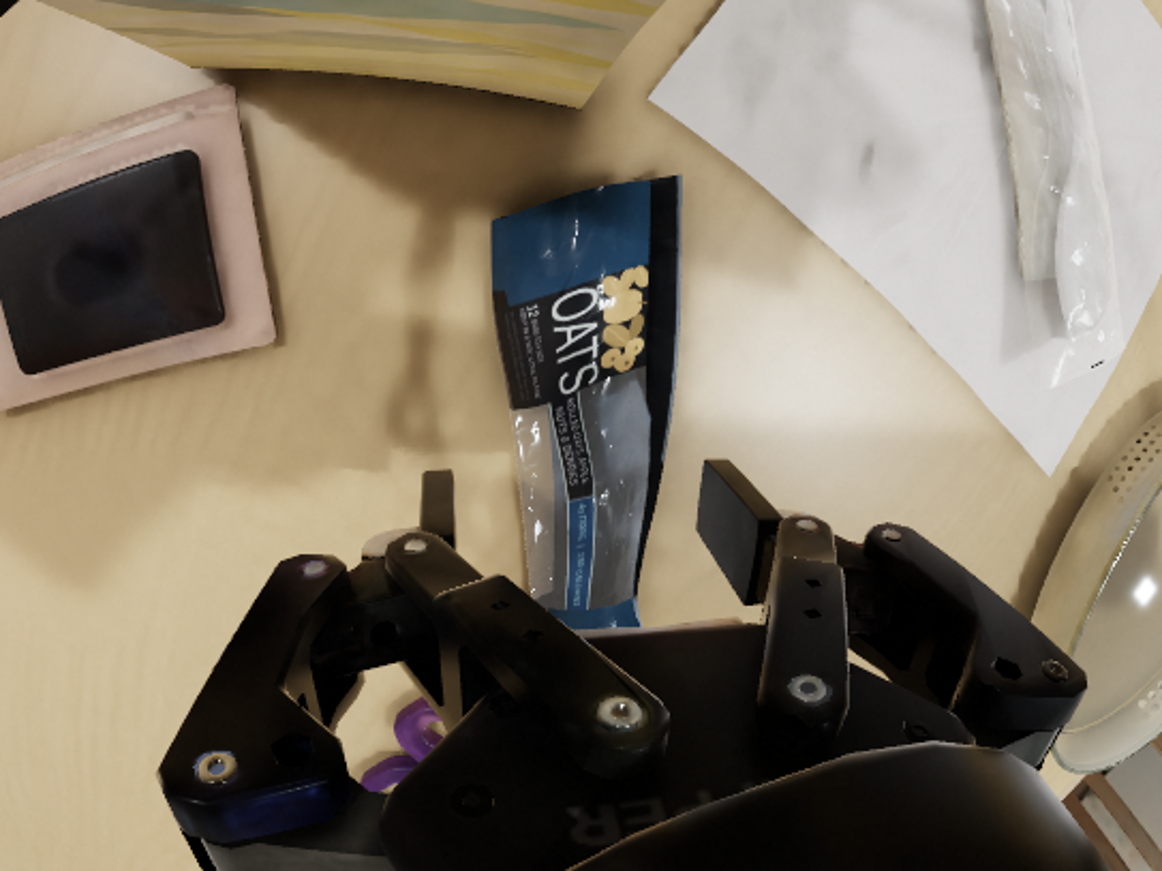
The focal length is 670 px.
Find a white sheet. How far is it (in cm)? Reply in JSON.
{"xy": [869, 54], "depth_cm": 14.2}
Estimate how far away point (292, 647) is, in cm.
9.5
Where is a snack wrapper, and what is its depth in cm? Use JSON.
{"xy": [568, 281], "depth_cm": 15.9}
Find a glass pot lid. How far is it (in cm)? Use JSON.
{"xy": [1154, 578], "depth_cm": 17.5}
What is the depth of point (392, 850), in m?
0.068
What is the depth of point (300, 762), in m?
0.077
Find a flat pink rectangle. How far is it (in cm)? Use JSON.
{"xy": [178, 240], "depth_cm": 15.6}
